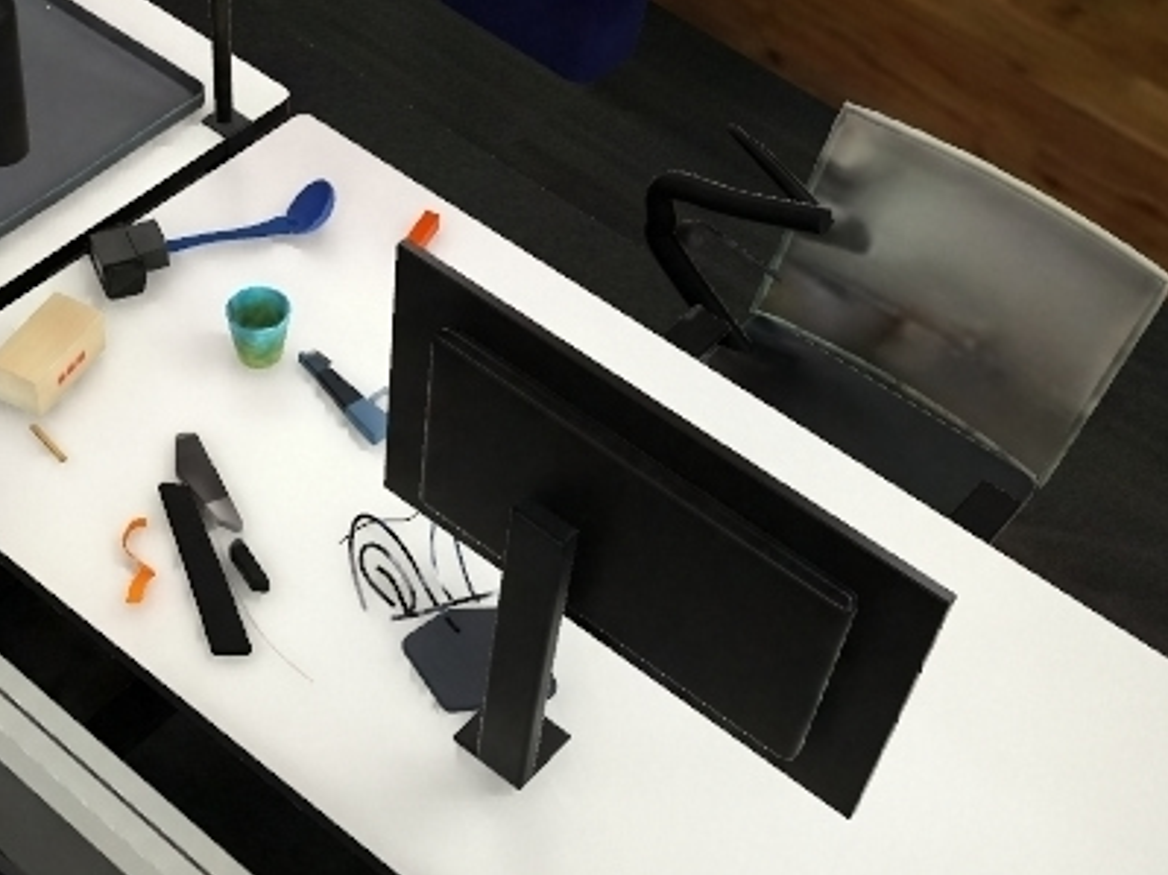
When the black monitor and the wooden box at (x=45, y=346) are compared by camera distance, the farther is the wooden box.
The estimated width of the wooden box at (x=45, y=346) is 0.09 m.
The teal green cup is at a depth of 2.16 m.
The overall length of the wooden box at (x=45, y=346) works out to 0.15 m.
